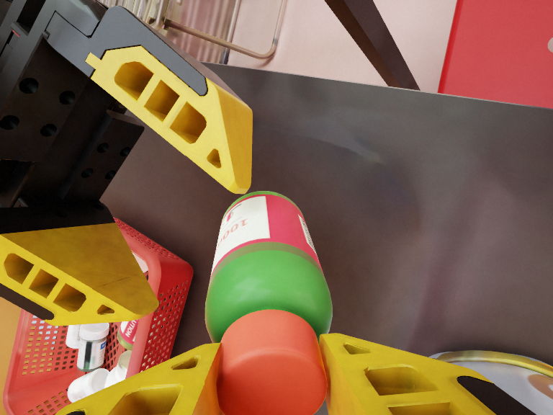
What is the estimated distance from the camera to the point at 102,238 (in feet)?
0.537

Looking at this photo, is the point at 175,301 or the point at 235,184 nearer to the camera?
the point at 235,184

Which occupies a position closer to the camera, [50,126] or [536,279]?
[50,126]

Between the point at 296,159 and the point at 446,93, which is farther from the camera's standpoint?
the point at 446,93

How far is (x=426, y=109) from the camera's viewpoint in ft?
0.799

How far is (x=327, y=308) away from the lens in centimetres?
9.9

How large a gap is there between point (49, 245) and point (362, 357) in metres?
0.132

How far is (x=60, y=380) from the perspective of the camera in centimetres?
46.5

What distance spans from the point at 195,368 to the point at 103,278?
0.088 m

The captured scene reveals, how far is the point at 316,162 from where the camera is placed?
0.290 metres

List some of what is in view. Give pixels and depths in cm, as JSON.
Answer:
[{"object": "red plastic basket", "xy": [30, 390], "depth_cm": 44.5}]

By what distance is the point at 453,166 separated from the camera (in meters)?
0.232

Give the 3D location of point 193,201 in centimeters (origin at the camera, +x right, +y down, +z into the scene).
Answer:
(-9.3, -0.7, 37.1)

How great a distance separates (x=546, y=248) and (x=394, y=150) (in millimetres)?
113

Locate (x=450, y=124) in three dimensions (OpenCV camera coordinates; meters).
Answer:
(0.122, -0.058, 0.235)

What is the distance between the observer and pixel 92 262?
0.477ft

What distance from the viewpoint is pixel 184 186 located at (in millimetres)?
380

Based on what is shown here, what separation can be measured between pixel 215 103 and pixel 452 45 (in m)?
0.554
